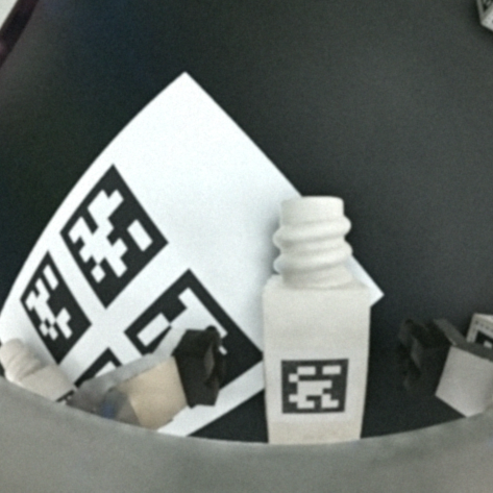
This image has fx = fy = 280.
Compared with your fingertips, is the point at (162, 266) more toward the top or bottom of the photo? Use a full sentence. The point at (162, 266) is closer to the top edge than the fingertips.
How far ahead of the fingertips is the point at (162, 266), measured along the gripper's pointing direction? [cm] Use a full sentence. The axial distance from the jaws to the point at (162, 266) is 2.8cm.
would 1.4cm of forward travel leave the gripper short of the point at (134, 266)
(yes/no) yes
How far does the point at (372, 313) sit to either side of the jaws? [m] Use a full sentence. To line the gripper up with the point at (372, 313), it needs to move 0.026m to the right.
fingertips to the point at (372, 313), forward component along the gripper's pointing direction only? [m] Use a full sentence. Looking down the gripper's axis, the fingertips are behind the point at (372, 313) by 0.023m.
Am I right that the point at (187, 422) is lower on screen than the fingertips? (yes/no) Yes.
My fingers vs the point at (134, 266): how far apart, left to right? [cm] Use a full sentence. Relative to the jaws, the side-to-side position of the point at (134, 266) is 7.2cm to the left.
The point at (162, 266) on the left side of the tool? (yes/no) yes
